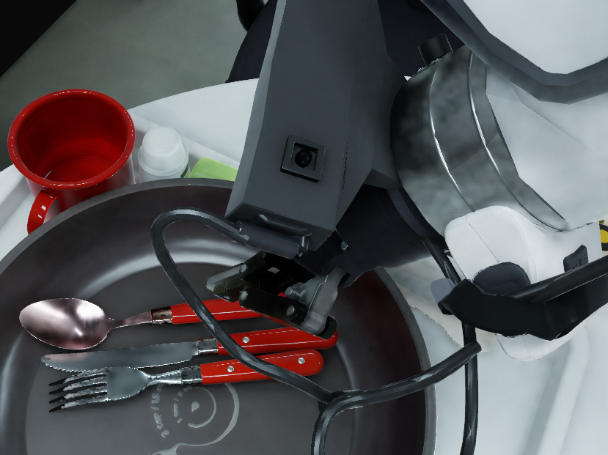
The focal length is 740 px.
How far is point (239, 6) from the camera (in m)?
1.16
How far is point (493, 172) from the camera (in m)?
0.27
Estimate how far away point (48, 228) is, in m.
0.52
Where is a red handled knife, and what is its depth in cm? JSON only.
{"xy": [144, 356], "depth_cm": 52.4}
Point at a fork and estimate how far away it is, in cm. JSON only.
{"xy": [212, 372], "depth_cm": 50.9}
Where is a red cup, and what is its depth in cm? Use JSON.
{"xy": [70, 140], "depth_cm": 59.9}
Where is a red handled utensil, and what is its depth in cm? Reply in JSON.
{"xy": [78, 331], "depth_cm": 53.4}
